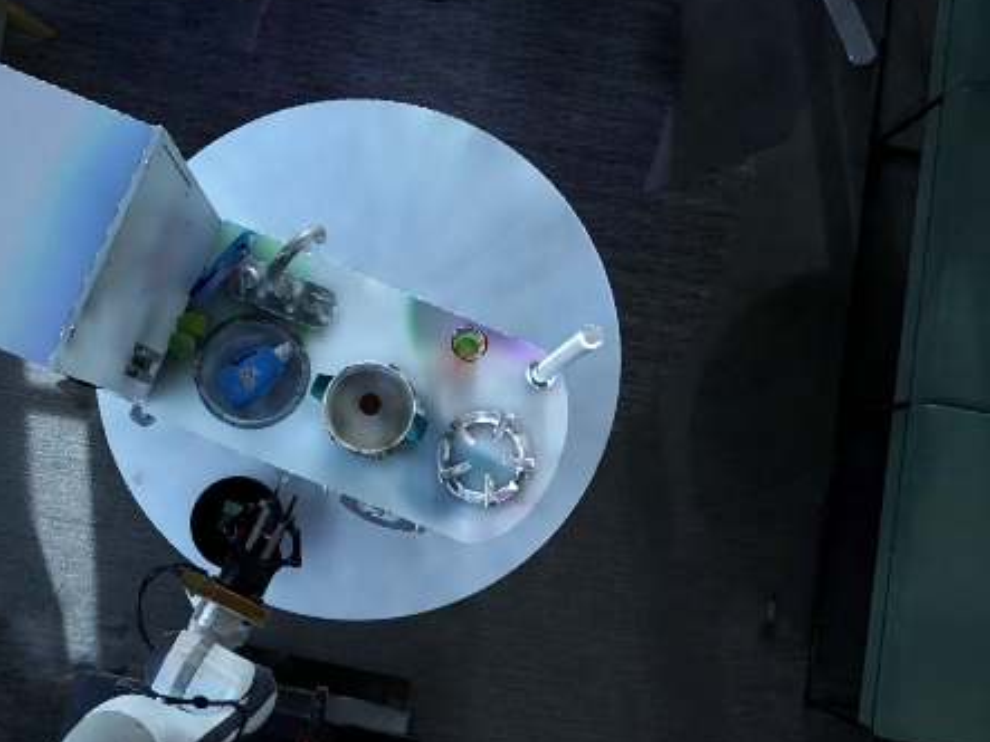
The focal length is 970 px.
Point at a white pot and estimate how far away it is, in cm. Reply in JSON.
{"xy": [336, 389], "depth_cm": 135.2}
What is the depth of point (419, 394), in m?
1.39
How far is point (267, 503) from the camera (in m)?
1.47
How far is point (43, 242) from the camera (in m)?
1.01
